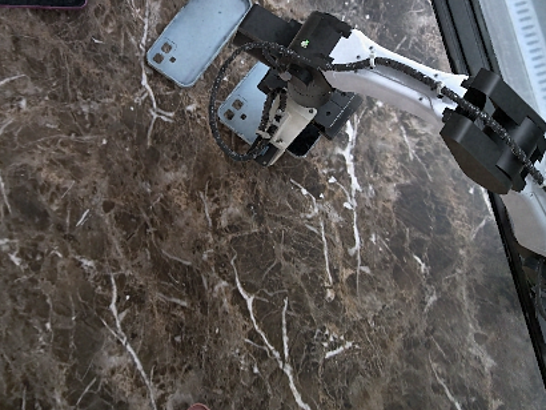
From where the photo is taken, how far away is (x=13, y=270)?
2874mm

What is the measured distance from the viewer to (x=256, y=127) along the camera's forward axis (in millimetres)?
2922

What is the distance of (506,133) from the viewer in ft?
8.181

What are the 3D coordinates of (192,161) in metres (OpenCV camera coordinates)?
(-0.104, -0.056, 2.913)

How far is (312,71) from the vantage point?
8.515ft

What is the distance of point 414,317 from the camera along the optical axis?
287.4 centimetres

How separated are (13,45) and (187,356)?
1.537ft

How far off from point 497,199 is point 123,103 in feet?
1.643

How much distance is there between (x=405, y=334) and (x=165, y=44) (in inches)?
19.39

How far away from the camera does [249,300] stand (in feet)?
9.427

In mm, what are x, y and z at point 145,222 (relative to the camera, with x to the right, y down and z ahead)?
(-163, 23, 2893)

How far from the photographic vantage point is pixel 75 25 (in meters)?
2.951

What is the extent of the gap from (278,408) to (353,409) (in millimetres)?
94

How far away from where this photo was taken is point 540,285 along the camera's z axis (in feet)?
9.026
